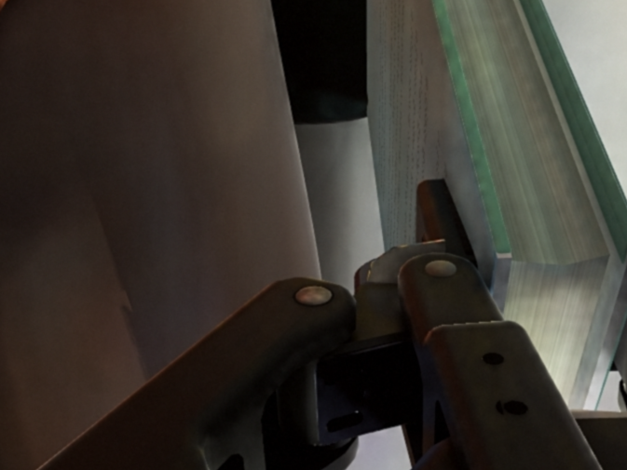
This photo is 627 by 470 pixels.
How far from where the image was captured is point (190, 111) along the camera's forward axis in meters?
0.409

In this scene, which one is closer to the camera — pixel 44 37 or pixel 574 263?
pixel 574 263

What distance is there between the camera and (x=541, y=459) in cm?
7.9

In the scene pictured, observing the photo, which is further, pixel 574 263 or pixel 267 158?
pixel 267 158

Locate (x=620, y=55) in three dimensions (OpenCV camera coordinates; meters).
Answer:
(0.293, -0.171, 0.813)

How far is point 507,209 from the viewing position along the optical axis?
0.427 ft

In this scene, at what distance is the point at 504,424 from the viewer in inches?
3.30

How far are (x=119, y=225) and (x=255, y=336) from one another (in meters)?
0.322

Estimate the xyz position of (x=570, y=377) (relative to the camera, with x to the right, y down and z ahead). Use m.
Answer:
(0.043, 0.024, 0.144)

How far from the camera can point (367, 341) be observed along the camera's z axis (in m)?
0.118

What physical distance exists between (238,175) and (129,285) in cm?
7.8

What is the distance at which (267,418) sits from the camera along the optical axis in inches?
5.04

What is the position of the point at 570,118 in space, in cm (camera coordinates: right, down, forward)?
(4.2, -1.9, 14.1)

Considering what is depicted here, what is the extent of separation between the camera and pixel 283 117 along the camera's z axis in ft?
1.588

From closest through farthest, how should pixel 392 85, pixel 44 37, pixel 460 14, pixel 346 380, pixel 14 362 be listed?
pixel 346 380, pixel 460 14, pixel 392 85, pixel 44 37, pixel 14 362

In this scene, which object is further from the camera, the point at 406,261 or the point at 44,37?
the point at 44,37

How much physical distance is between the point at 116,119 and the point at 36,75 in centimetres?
4.0

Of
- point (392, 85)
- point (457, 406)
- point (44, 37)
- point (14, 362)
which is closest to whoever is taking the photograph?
point (457, 406)

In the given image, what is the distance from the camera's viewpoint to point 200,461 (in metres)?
0.089

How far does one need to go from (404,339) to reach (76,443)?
0.047 metres

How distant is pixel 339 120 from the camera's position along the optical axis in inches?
29.53

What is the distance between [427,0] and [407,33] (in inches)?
1.59

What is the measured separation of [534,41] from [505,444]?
0.101m
